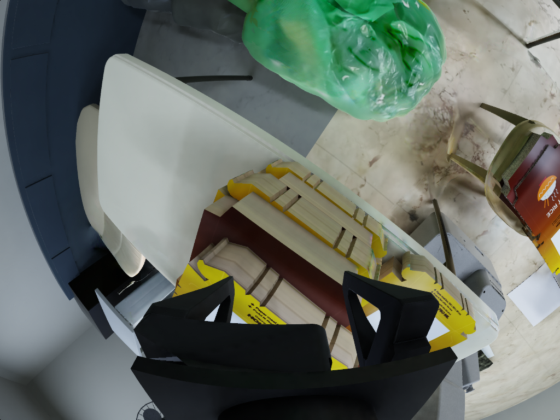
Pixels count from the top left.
Q: Need the farther of point (380,255) and point (245,296) from the camera.
[1] point (245,296)
[2] point (380,255)
A: 2
Q: Let me know the depth of point (211,250).
[1] 5.9 cm
[2] 24.1 cm
[3] 11.9 cm
[4] 48.6 cm
A: 2
Q: In three-dimensional space, how far apart are point (216,213) and point (380,255)?
[1] 13.5 cm
[2] 7.6 cm
[3] 23.8 cm
A: 3
Q: Which object has the greater depth, point (328,390) or point (216,213)?
[1] point (216,213)
[2] point (328,390)
A: 1
Q: Between point (343,337) and point (367,19), which is at greater depth?
[1] point (367,19)
[2] point (343,337)
A: 1
Q: Can you measure point (343,337) to point (367,19)?
[1] 28.8 cm
[2] 62.0 cm
A: 2
